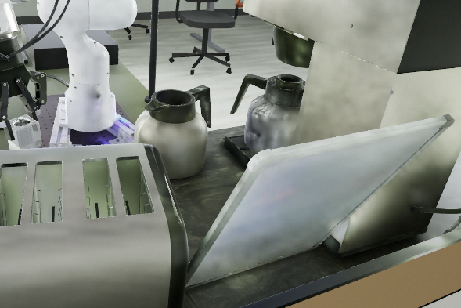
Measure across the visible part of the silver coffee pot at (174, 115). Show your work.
True size ≈ 20.3 cm
Opposite edges: (172, 89), (172, 180)
Size in the image = 180 − 89 = 91 px
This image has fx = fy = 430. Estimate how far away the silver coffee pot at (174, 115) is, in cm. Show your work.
Distance = focal length × true size ÷ size in the image = 430 × 20.3 ÷ 91 = 95.9 cm
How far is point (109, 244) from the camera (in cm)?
50.2
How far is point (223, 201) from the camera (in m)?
0.883
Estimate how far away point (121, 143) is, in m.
1.264
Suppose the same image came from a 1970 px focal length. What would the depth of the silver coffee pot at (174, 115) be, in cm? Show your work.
Distance = focal length × true size ÷ size in the image = 1970 × 20.3 ÷ 91 = 439.5 cm
